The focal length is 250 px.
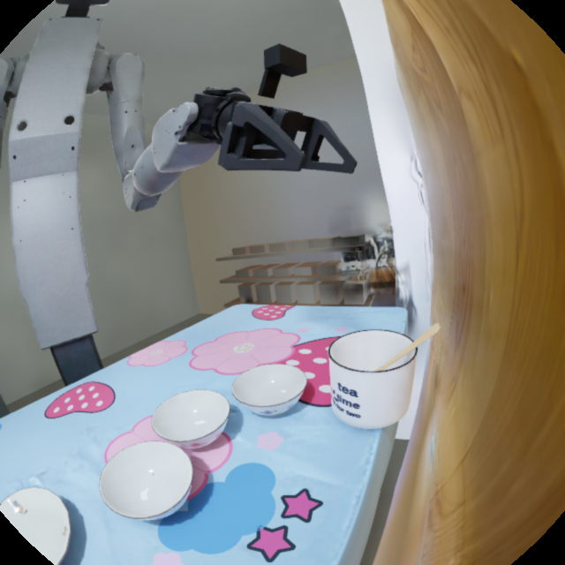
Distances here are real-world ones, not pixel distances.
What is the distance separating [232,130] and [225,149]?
0.020m

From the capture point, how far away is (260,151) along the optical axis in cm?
23.6

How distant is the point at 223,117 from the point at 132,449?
0.370 meters

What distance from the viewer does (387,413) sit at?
21.1cm

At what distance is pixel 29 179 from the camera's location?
318mm

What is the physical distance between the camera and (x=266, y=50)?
177mm

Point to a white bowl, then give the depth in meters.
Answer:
[178, 418], 0.250 meters

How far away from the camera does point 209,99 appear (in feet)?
0.850

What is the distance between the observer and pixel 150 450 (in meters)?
0.179

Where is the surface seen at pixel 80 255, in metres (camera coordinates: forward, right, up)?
(0.440, -0.461, 0.062)

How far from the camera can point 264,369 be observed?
321mm

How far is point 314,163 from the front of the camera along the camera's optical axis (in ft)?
0.901

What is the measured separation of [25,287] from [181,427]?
18.97 inches

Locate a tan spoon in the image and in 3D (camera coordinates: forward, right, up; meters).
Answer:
(413, 345), at (0.224, 0.133, -0.064)

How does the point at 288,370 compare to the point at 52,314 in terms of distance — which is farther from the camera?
the point at 52,314

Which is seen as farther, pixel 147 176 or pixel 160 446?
pixel 147 176

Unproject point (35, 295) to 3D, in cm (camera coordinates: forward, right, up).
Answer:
(35.9, -54.3, -2.8)

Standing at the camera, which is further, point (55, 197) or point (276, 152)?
point (55, 197)

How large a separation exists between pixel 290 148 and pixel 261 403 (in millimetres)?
277
